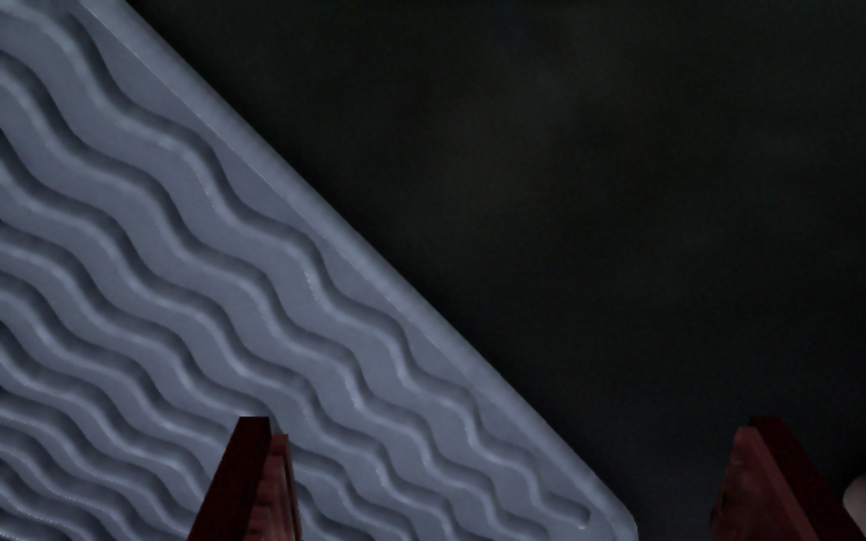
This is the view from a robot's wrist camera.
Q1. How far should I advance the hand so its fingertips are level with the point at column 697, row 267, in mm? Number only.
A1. 44

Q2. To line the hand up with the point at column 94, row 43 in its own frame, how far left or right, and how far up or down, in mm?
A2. left 62, up 52

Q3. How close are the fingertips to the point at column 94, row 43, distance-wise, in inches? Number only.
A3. 4

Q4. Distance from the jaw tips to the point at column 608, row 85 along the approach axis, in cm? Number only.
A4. 4

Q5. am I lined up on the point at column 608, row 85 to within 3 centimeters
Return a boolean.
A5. false

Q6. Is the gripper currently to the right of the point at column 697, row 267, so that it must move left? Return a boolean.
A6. false

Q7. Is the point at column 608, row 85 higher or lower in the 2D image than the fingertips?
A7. higher

